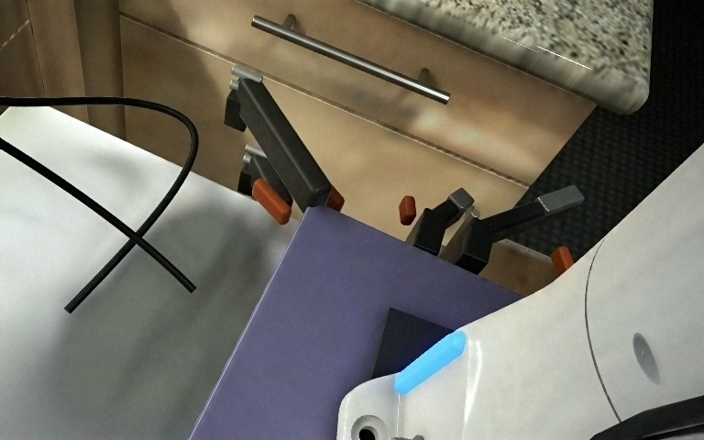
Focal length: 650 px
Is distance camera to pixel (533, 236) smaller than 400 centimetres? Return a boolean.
True

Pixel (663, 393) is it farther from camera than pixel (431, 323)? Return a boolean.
False

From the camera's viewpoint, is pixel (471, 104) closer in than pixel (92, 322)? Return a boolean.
False

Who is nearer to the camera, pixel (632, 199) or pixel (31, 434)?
pixel (31, 434)

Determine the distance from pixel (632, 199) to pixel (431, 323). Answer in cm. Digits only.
166.2

